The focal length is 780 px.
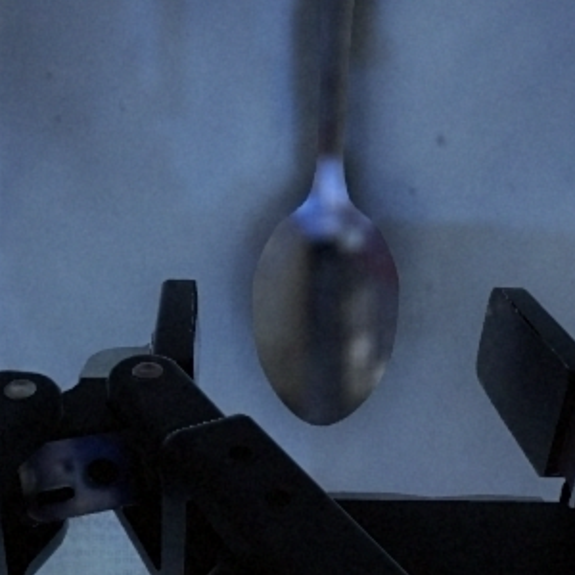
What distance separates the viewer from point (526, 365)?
14.9 centimetres

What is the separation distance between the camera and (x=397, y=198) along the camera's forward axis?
203mm

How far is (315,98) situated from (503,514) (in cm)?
12.6

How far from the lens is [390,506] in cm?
9.8

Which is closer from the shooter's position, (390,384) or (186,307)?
(186,307)

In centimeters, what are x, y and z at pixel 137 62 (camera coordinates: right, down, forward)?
(-3.8, -5.6, 19.4)

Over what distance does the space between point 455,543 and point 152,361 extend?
0.171 feet

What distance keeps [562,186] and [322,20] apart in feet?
0.242

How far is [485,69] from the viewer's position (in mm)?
200

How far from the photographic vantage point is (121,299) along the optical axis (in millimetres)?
203

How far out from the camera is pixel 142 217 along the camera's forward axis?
0.200 m

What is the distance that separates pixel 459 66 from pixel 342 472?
0.109m

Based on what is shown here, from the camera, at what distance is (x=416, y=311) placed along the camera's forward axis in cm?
20.8

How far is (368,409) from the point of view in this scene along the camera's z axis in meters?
0.212

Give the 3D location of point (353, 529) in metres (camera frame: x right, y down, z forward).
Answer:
(0.007, 0.026, 0.083)

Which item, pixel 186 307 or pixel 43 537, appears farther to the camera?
pixel 186 307

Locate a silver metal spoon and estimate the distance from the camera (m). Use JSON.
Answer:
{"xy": [328, 357], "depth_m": 0.195}

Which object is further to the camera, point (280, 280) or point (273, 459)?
point (280, 280)
